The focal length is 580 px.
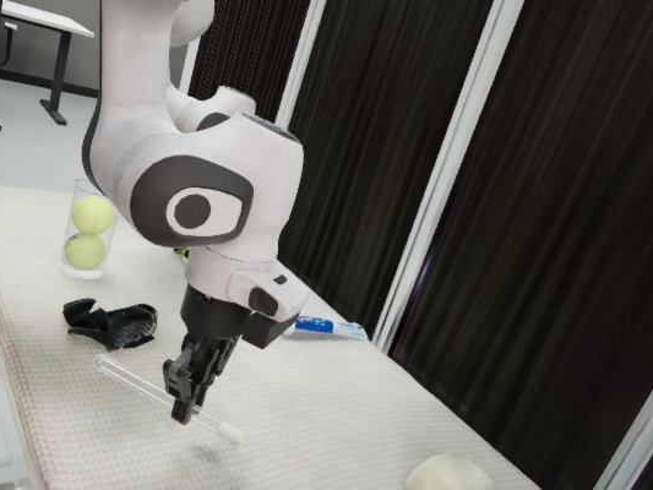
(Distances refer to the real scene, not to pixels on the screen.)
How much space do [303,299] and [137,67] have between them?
0.274 meters

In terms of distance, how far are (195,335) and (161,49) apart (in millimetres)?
282

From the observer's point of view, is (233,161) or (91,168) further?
(91,168)

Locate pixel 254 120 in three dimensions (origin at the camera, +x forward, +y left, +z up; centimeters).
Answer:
(53.4, 6.7, 11.5)

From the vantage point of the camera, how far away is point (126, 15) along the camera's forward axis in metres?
0.495

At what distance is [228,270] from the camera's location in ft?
1.851

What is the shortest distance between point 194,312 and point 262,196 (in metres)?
0.147

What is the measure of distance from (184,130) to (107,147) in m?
0.481

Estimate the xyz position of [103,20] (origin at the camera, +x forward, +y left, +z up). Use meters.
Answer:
(0.503, 0.196, 0.197)

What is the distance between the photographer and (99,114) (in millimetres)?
555

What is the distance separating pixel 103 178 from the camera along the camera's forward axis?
20.78 inches

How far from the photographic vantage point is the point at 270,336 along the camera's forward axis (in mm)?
569

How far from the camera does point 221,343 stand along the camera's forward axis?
2.105ft

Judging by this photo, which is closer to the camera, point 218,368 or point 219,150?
point 219,150

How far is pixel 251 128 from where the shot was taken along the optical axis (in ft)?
1.728

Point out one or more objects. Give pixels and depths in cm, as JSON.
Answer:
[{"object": "clear test tube", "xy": [102, 364], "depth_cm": 68.5}, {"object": "clear plastic cylinder", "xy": [79, 261], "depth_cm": 93.6}, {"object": "black strap", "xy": [97, 324], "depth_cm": 82.4}]

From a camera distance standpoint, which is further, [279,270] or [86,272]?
[86,272]

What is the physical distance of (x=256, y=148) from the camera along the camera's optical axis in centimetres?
52.6
